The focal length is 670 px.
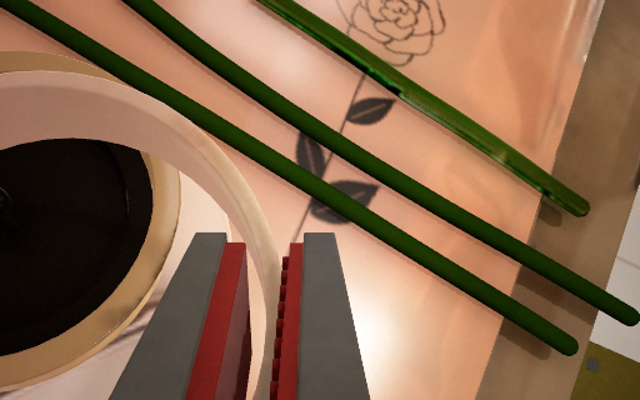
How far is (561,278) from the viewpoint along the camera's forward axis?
240 mm

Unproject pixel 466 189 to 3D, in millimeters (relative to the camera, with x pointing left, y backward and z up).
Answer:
(-55, -251, 4)

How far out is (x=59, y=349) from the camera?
0.16 meters

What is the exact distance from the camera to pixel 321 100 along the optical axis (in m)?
0.25

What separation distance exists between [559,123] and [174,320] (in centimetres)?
22.1

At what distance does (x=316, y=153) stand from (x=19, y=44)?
112 millimetres

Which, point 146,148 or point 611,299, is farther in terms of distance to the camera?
point 611,299

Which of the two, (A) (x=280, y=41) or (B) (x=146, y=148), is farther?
(A) (x=280, y=41)

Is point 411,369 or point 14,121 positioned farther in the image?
point 411,369

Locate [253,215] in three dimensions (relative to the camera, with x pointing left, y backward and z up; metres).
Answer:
(0.011, -0.105, -0.002)

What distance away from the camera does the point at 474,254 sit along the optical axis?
244 mm

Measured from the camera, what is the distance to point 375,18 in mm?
263

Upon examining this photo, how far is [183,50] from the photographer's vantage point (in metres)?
0.25

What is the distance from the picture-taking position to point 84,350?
15.6 centimetres

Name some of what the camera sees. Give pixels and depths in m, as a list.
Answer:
- tape roll (96, 109): 0.114 m
- long green stem (354, 53): 0.249 m

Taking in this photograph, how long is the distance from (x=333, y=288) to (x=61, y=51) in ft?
0.62

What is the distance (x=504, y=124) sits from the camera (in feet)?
0.85

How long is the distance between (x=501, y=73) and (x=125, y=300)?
17.6cm
